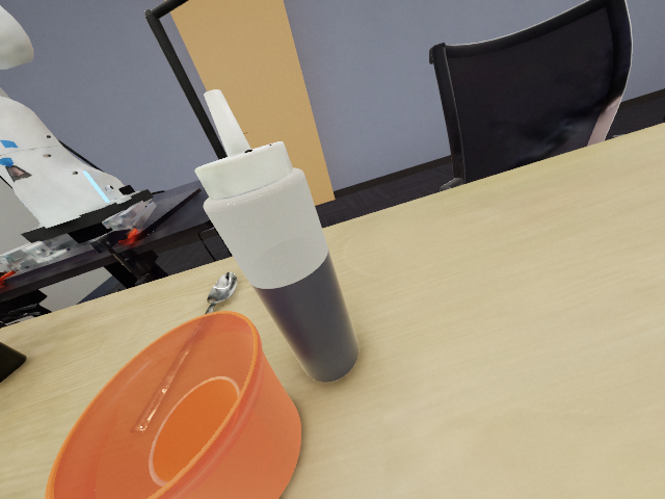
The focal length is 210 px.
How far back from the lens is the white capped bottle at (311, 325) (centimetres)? Roughly 11.6 cm from the viewpoint.
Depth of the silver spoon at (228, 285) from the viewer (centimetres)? The depth is 28.5 cm.
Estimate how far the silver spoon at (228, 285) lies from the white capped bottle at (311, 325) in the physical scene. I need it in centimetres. Roughly 21.4 cm in a straight line.
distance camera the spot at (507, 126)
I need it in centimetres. Looks like 55.8 cm.
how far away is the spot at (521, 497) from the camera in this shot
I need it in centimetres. Roughly 9.1 cm from the viewpoint.
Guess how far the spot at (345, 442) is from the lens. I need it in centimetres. 12.2 cm, roughly.
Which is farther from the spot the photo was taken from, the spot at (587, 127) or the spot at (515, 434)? Probably the spot at (587, 127).
